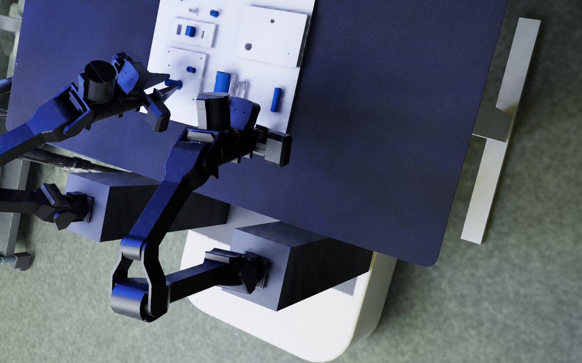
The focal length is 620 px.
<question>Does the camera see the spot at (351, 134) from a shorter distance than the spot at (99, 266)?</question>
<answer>yes</answer>
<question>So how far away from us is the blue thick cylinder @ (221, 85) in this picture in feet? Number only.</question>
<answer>4.2</answer>
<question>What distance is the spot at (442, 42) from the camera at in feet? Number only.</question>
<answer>3.7</answer>
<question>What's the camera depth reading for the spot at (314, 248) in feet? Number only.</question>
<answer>4.6</answer>
